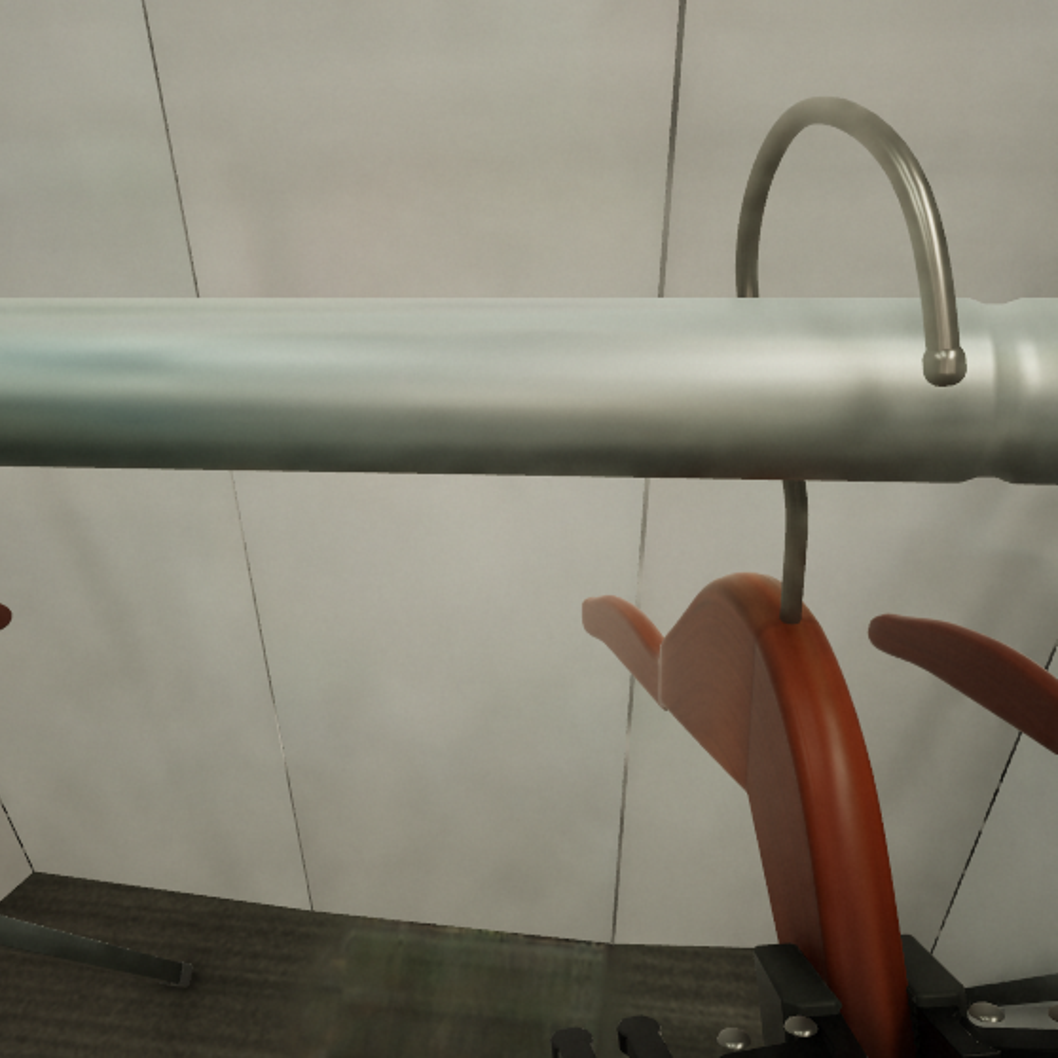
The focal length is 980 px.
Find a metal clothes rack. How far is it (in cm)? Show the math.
Location: (349, 361)
Endpoints: (451, 298), (451, 473)
Size in pixels = 473 − 298 = 175 px
Actual size ≈ 2.5 cm
Distance from the camera = focal length × actual size ÷ size in pixels = 980 × 2.5 ÷ 175 = 14.0 cm
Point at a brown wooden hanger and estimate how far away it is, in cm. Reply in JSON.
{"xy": [791, 729], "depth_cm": 15.8}
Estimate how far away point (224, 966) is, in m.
1.318
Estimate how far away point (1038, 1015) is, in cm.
104.2
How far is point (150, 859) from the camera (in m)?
1.380
